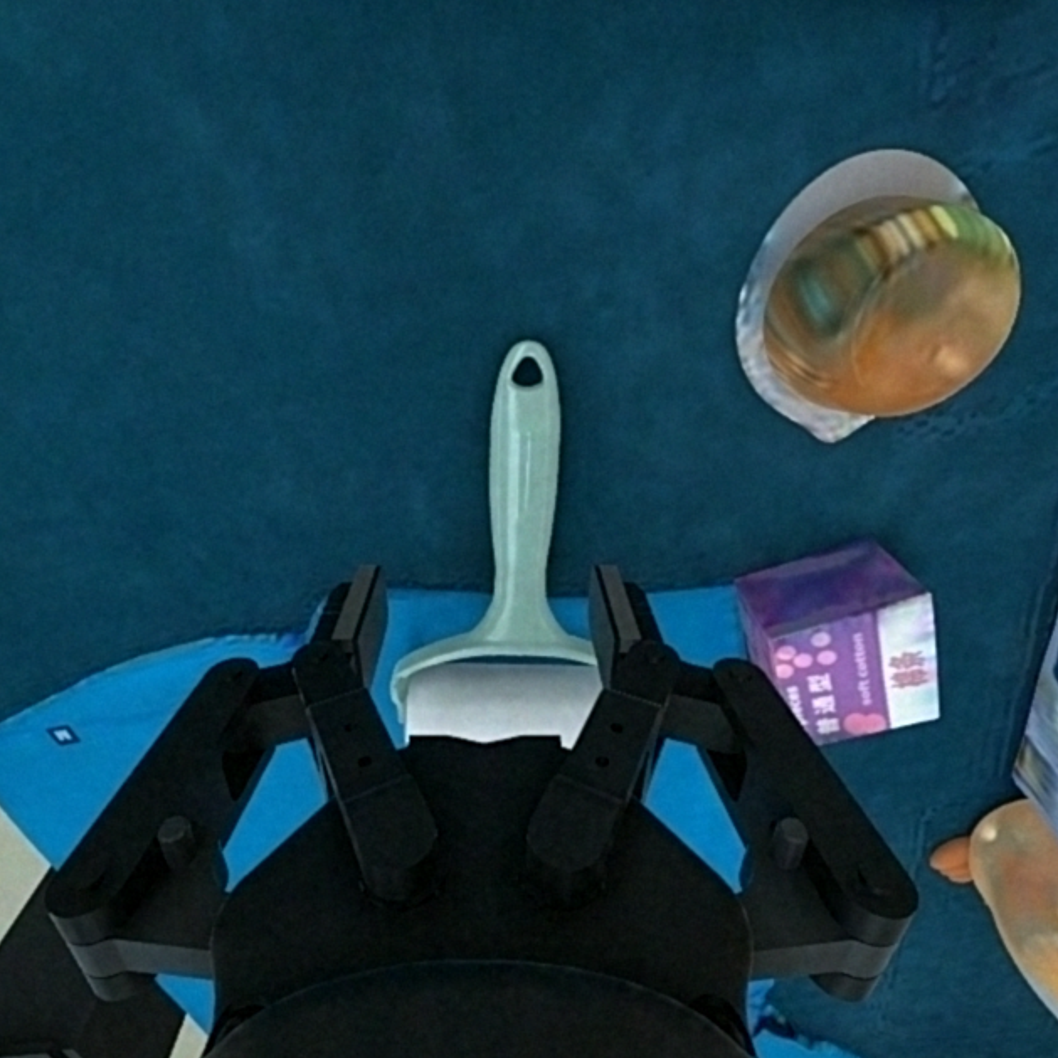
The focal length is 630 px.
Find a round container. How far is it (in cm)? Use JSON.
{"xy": [835, 301], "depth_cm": 19.9}
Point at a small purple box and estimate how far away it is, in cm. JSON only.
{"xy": [855, 682], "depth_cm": 26.4}
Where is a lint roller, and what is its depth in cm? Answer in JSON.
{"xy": [460, 710], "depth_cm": 28.1}
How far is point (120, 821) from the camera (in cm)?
10.8
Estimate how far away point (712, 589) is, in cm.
29.6
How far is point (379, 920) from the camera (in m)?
0.094
